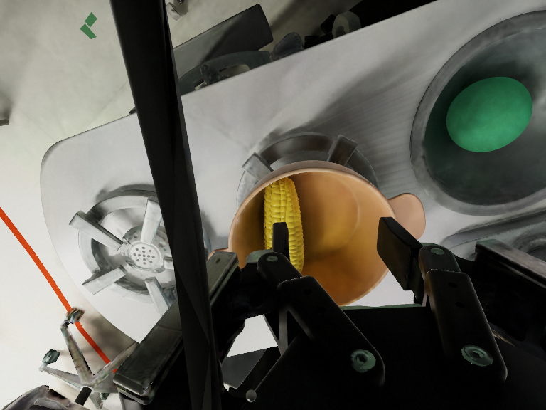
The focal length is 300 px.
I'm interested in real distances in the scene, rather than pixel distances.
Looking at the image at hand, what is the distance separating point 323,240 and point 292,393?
0.649ft

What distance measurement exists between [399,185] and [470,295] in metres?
0.204

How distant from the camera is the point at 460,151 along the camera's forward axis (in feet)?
1.022

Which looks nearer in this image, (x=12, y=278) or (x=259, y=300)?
(x=259, y=300)

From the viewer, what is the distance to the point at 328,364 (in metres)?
0.074

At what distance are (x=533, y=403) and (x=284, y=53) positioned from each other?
0.891ft

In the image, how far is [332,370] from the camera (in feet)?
0.232

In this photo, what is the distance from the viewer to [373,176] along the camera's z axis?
261mm

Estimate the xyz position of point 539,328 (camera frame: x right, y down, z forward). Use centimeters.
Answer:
(8.5, 4.0, 9.6)

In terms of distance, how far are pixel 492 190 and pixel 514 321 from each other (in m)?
0.237

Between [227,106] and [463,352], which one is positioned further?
[227,106]

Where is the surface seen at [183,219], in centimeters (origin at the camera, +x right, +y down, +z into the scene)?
(-1.2, 0.2, 4.2)

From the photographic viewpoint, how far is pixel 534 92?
27.8cm

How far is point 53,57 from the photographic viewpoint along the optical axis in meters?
1.058

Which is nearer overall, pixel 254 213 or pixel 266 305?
pixel 266 305

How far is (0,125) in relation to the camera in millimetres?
1133

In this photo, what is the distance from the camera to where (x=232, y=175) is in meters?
0.276
